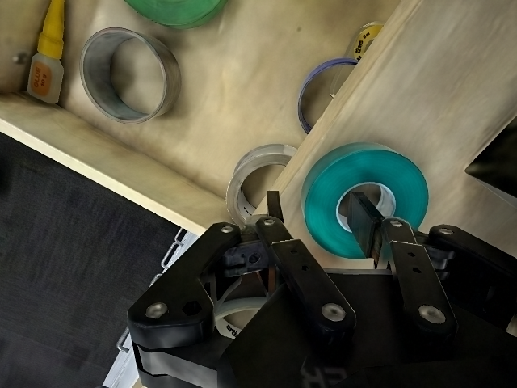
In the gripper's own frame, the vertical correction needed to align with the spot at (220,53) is 9.2 cm up.
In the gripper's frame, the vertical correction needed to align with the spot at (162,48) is 9.6 cm up.
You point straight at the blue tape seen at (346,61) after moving 4.5 cm to the right and 8.4 cm up.
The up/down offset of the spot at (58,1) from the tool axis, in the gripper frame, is 13.6 cm up.
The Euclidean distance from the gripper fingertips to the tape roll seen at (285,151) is 13.4 cm.
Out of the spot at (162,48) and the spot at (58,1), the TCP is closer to the spot at (162,48).
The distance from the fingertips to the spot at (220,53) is 20.9 cm.
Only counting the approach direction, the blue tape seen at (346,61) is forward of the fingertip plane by 13.2 cm.
